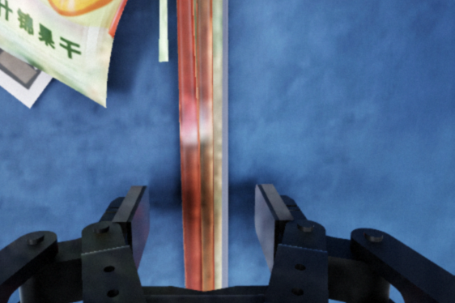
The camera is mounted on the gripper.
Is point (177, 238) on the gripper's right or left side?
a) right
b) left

b) left

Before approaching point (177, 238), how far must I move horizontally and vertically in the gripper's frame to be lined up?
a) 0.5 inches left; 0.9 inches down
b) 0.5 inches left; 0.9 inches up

a) 0.5 inches left; 0.9 inches down

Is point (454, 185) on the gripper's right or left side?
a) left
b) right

b) right

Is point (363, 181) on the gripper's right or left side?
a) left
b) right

b) right

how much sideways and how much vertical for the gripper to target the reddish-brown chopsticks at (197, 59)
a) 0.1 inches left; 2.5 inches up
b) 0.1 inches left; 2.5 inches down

a) 0.1 inches left; 2.5 inches up

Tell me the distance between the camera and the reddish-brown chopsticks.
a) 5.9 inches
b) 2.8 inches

a) 5.9 inches

